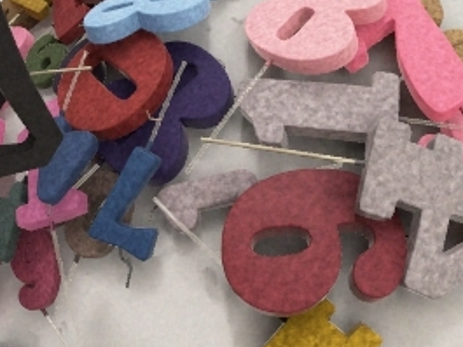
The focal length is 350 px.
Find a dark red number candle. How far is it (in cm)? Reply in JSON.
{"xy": [289, 281], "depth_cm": 12.5}
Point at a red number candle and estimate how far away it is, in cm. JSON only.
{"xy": [91, 105], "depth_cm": 15.8}
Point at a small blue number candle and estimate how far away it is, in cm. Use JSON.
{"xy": [63, 161], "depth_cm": 14.4}
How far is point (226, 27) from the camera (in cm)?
19.1
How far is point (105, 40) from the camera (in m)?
0.157
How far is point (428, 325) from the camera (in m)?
0.136
